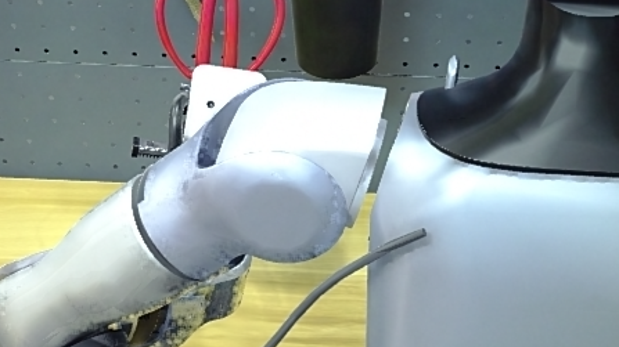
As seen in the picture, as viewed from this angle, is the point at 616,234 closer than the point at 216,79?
Yes

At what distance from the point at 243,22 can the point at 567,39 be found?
2.134ft

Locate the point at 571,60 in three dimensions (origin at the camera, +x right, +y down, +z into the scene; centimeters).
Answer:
(11.8, -5.1, 79.1)

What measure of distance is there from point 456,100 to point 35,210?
29.87 inches

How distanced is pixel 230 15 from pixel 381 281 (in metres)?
0.455

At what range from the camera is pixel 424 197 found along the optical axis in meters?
0.811

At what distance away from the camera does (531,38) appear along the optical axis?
806 mm

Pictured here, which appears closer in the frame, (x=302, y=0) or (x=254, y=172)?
(x=254, y=172)

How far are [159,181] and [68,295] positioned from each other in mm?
86

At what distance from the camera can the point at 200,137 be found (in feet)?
2.875

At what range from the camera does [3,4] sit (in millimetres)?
1422

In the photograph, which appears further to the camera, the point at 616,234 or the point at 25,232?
the point at 25,232

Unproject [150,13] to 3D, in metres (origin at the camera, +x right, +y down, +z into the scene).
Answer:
(-0.130, -0.131, 1.417)

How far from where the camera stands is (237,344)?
4.565ft

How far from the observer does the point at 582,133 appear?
0.785m

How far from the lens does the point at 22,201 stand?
1522 millimetres

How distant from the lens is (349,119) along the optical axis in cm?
83.9
